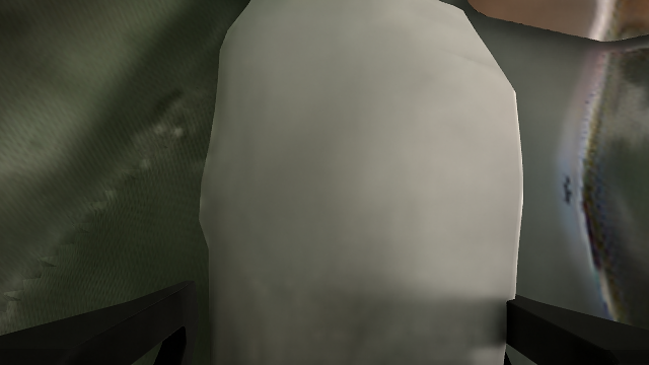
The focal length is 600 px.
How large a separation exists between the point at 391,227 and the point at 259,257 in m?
0.033

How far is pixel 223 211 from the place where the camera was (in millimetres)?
158

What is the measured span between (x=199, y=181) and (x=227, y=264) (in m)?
0.089

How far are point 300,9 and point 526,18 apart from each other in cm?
9.0

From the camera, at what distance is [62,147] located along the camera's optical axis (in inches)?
8.29

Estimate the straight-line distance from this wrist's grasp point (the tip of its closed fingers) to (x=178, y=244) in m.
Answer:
0.079

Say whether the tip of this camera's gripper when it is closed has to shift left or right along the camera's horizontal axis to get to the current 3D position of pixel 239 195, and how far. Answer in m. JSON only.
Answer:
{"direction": "left", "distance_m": 0.024}

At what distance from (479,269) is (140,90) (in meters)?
0.146

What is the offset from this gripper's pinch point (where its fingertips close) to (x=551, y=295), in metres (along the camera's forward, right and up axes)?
(0.034, 0.075, -0.005)

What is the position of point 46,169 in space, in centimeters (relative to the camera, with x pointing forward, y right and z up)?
(21.0, -9.7, 0.4)

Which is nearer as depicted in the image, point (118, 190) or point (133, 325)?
point (133, 325)

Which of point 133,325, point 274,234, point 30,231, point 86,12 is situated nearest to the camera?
point 133,325

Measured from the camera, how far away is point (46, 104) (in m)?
0.198

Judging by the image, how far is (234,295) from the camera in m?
0.145

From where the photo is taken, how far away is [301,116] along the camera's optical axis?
0.524 feet

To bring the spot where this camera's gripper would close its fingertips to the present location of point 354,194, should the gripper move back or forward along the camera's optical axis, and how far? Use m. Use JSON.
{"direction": "back", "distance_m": 0.028}

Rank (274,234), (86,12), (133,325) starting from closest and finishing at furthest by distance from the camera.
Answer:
1. (133,325)
2. (274,234)
3. (86,12)

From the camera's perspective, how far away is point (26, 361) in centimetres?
9.0

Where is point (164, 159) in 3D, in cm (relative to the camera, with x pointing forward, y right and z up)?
(23.8, -6.3, 0.9)

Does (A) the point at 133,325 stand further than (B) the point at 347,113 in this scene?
No

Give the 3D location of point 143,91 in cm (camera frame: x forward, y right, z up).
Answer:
(22.4, -6.8, 3.4)

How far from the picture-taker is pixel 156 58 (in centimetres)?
22.1

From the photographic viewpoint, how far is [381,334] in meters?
0.127

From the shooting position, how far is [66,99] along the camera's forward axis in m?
0.203

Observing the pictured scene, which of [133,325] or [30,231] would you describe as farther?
[30,231]

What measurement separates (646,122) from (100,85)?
0.197 metres

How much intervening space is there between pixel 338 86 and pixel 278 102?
0.017 m
